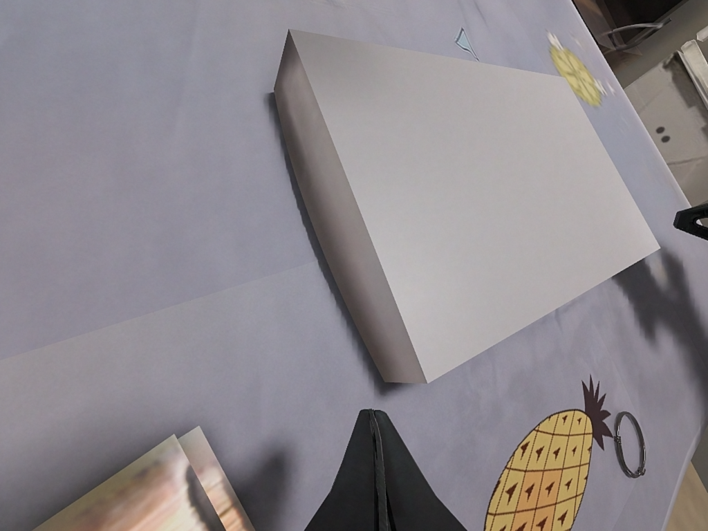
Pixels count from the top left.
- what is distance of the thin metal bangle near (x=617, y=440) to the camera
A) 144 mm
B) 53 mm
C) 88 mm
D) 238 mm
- D) 238 mm
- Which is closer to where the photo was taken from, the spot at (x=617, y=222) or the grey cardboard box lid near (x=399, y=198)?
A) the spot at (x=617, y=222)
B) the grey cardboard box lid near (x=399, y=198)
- B) the grey cardboard box lid near (x=399, y=198)
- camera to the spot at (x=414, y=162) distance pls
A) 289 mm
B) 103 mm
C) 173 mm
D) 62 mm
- C) 173 mm
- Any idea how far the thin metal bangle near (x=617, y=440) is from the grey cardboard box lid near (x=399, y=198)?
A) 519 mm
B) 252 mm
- B) 252 mm
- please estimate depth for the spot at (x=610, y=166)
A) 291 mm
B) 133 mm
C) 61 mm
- A) 291 mm
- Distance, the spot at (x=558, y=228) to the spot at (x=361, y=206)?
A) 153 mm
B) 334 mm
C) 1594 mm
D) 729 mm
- A) 153 mm
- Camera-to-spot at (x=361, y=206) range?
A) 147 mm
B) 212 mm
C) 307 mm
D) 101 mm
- A) 147 mm
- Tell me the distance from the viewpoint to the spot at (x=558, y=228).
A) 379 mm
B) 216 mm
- B) 216 mm
